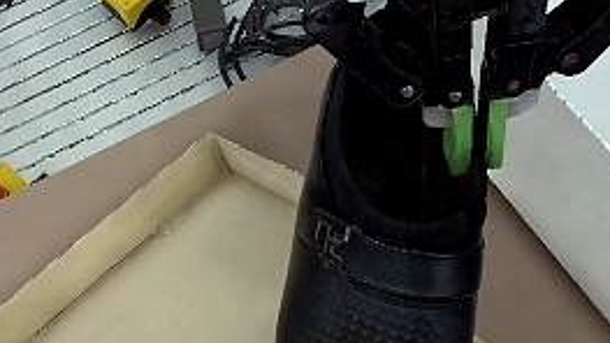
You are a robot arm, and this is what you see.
Between the dark grey bar located at (209, 5) and the point at (175, 260), the one lying at greater depth is the dark grey bar located at (209, 5).
Straight-line distance, the point at (56, 195) to the dark grey bar located at (209, 5): 13 in.
The point at (416, 154) sits 13 in from the camera.
Of the point at (529, 73) and the point at (606, 325), the camera is closer to the point at (529, 73).
